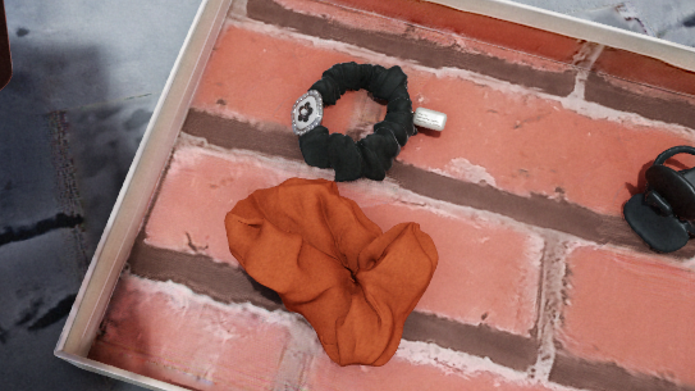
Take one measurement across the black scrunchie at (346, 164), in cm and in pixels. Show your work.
Physical size ≈ 6.9 cm
Opposite edges: (315, 166), (408, 76)
Apparent size = √((408 - 315)² + (166 - 76)²) = 129 px
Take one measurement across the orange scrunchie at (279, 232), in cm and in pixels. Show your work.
Physical size ≈ 8.3 cm
Opposite edges: (273, 187), (404, 321)
Apparent size = √((404 - 273)² + (321 - 187)²) = 187 px
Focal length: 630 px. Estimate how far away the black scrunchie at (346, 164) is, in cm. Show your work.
Distance = focal length × physical size / apparent size = 630 × 6.9 / 129 = 33.7 cm
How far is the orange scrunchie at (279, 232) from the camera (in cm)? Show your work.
Distance = focal length × physical size / apparent size = 630 × 8.3 / 187 = 28.0 cm
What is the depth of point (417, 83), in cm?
35.8
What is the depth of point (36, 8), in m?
0.36
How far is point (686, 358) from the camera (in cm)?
30.8
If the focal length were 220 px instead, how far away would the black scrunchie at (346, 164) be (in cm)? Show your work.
Distance = focal length × physical size / apparent size = 220 × 6.9 / 129 = 11.8 cm
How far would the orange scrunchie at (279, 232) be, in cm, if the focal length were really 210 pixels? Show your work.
Distance = focal length × physical size / apparent size = 210 × 8.3 / 187 = 9.3 cm
